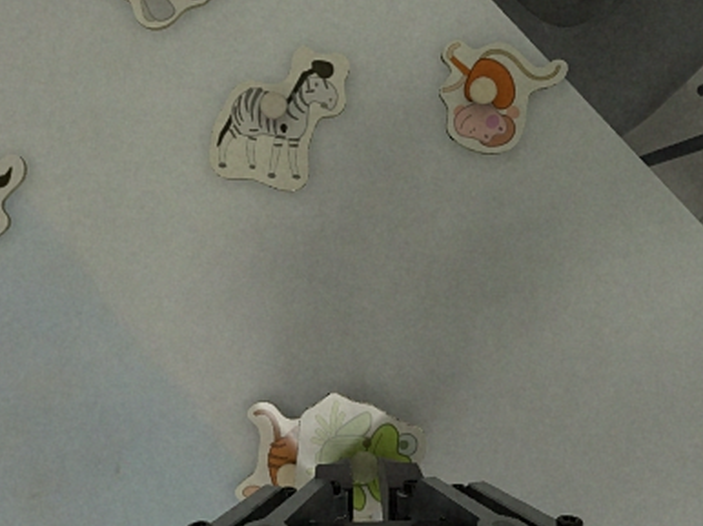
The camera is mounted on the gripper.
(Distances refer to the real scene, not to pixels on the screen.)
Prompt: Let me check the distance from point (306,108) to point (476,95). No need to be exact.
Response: Around 3 inches

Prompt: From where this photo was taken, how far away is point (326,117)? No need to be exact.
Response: Around 11 inches

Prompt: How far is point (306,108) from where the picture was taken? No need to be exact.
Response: Around 11 inches

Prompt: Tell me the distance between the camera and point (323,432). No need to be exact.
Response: Around 9 inches

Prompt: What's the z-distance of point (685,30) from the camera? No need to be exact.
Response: Around 31 inches

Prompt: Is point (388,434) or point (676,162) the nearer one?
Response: Point (388,434)

